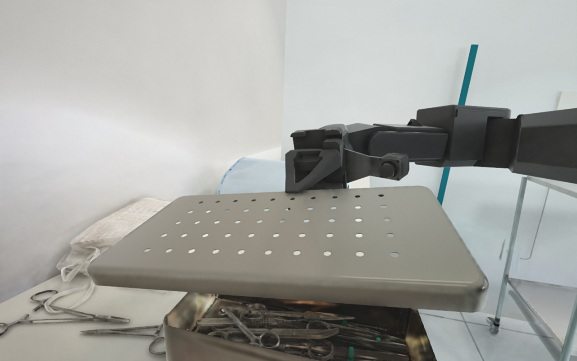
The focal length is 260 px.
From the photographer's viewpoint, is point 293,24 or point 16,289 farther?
point 293,24

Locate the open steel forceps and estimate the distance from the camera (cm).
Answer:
(90, 317), 33.2 cm

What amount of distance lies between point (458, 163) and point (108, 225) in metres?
0.634

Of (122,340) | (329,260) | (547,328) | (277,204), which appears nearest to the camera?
(329,260)

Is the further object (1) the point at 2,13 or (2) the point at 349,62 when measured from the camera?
(2) the point at 349,62

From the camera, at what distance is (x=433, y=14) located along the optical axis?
1244mm

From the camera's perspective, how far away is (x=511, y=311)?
1433 mm

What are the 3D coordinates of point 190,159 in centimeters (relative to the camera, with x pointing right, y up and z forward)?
(-29.1, 6.1, 76.4)

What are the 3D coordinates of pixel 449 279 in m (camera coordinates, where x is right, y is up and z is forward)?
(0.081, -0.050, 0.130)

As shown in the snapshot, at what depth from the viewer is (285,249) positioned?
17.4 centimetres

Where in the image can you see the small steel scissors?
[231, 315]

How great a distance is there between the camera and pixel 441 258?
145mm

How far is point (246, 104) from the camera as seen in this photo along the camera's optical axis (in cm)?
107.6

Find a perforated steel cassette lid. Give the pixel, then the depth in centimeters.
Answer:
(423, 267), 14.0 centimeters

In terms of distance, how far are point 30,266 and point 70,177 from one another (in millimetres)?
152

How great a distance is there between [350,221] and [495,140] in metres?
0.423

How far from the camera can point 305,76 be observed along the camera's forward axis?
146.7 cm

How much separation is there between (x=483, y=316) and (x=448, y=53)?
143.0cm

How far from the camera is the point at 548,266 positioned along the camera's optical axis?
1.338m

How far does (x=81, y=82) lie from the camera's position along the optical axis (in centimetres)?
45.5
